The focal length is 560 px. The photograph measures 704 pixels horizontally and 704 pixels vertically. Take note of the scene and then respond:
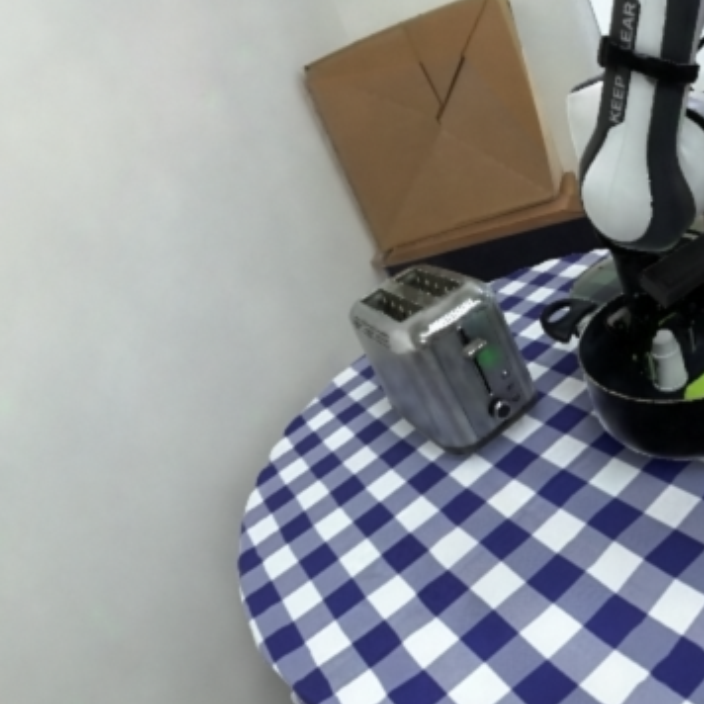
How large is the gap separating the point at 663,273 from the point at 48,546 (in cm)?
79.3

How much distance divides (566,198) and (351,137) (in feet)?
1.86

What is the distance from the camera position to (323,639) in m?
0.55

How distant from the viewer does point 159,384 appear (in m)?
0.86

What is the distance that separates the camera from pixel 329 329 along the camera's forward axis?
4.198 feet

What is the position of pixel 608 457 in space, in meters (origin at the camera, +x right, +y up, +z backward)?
(0.280, -0.123, -0.566)

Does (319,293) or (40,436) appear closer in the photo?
(40,436)

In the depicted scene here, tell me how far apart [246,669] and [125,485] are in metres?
0.39

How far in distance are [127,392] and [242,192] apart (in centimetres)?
48.9

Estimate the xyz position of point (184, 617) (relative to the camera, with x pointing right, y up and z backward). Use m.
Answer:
(-0.280, -0.420, -0.801)

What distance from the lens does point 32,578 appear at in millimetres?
615

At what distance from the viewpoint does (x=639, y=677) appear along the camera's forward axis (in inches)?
13.87

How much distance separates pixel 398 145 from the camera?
1319mm

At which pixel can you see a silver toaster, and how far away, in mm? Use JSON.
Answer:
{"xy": [451, 360], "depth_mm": 634}

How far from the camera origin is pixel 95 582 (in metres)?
0.69

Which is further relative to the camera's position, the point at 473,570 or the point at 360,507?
the point at 360,507

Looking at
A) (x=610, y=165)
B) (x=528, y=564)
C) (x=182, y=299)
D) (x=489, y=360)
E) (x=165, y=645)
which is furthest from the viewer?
(x=182, y=299)

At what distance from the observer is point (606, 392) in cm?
50.8
